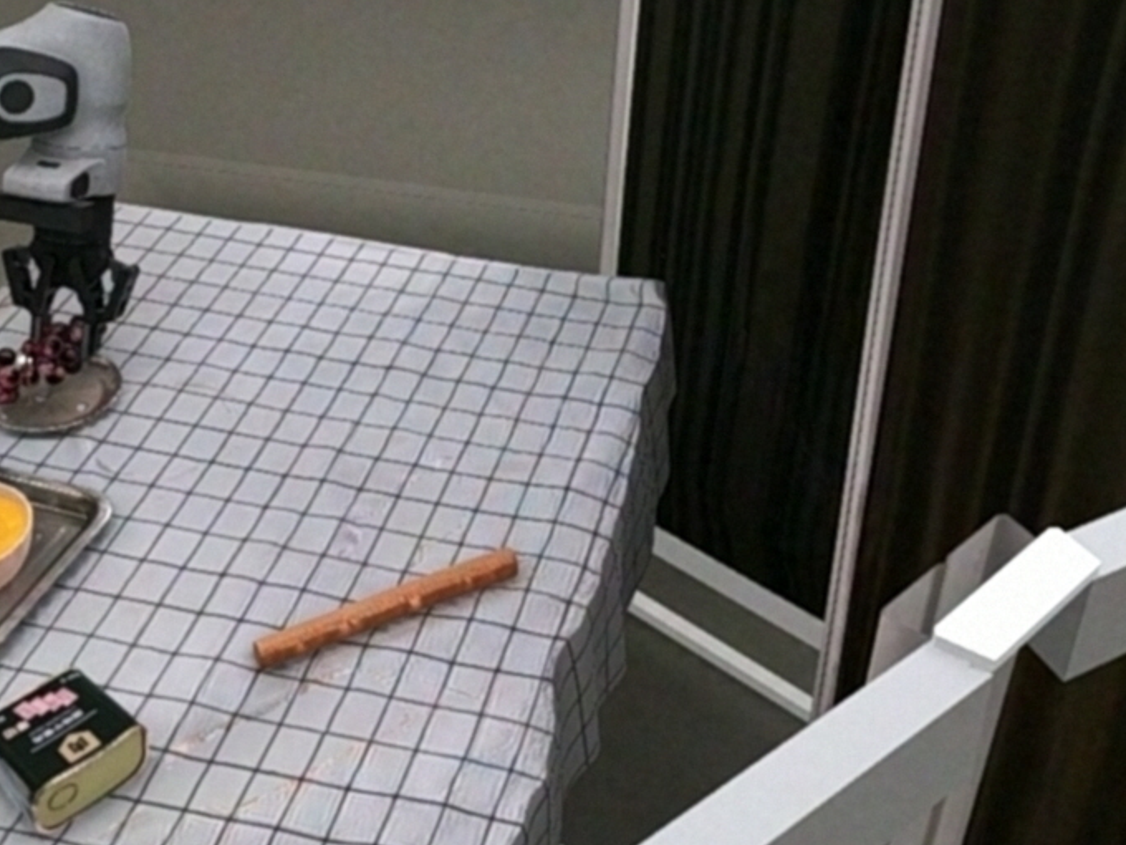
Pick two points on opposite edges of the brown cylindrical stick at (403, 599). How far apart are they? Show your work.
Actual size ≈ 23.7 cm
Edge pixels: (255, 655), (516, 558)
Size in the image = sqrt((516 - 255)^2 + (655 - 558)^2) = 278 px
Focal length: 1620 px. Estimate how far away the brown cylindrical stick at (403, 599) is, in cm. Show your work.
Distance from the camera = focal length * actual size / size in the image = 1620 * 23.7 / 278 = 138.1 cm
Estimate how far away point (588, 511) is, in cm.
152.0
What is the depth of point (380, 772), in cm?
124.6
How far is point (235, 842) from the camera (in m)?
1.188
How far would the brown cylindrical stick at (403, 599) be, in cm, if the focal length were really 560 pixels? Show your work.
Distance from the camera = focal length * actual size / size in the image = 560 * 23.7 / 278 = 47.7 cm
